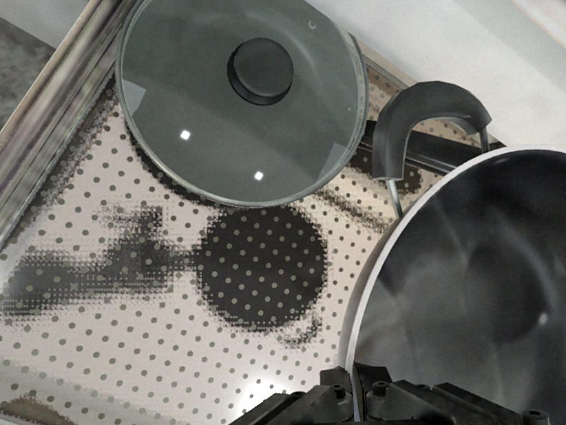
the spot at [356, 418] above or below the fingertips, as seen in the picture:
below
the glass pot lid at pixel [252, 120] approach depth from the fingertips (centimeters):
16.4
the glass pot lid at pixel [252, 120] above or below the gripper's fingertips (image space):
above
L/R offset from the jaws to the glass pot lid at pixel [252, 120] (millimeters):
left by 71
